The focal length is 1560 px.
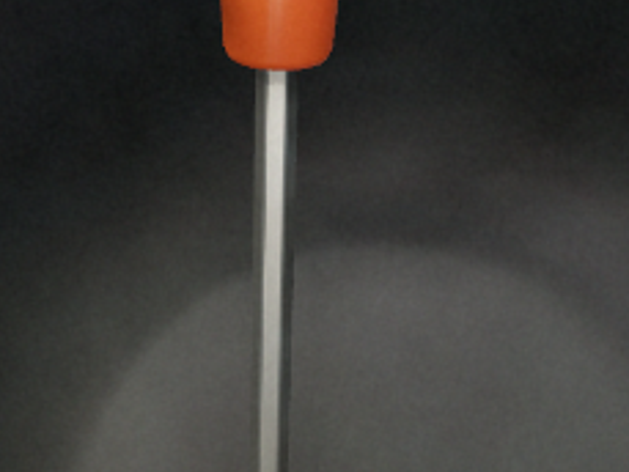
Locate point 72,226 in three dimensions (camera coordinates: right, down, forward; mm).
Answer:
(-33, -1, 212)

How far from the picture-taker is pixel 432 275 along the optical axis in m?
0.221

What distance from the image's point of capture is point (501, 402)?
0.219 metres

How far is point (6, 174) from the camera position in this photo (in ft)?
0.661

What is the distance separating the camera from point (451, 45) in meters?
0.205

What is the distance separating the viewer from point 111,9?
0.614ft

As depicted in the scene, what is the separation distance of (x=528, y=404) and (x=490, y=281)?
0.059 ft

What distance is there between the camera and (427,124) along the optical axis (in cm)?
21.5

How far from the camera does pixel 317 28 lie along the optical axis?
154 millimetres

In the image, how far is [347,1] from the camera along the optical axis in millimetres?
198

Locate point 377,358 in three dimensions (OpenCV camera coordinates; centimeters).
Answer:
(0.9, 1.7, 22.0)

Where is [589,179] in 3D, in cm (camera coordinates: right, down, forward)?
(3.7, -0.8, 21.4)

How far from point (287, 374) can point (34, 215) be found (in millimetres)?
51

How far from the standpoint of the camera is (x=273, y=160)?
16.3 centimetres
